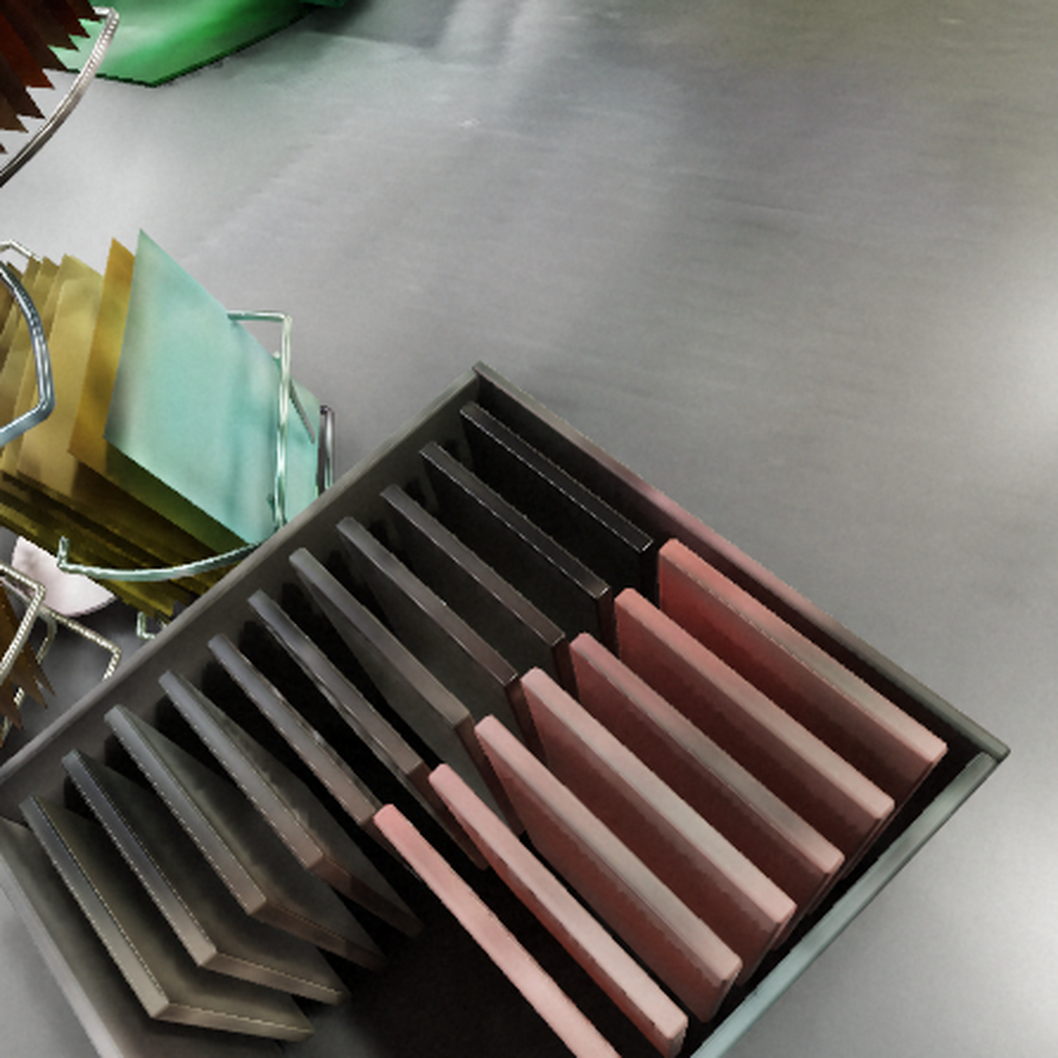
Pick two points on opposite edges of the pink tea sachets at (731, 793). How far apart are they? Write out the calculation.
Real span: about 5.3 cm
Edge pixels: (571, 641), (831, 889)
Span in pixels = sqrt((831 - 571)^2 + (889 - 641)^2) = 359 px
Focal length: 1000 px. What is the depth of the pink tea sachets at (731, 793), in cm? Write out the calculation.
Distance = focal length * real span / span in pixels = 1000 * 5.3 / 359 = 14.8 cm
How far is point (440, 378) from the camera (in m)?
0.31
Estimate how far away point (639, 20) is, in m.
0.37
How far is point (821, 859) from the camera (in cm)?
14.1
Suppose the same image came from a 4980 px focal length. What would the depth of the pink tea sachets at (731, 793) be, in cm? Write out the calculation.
Distance = focal length * real span / span in pixels = 4980 * 5.3 / 359 = 73.5 cm
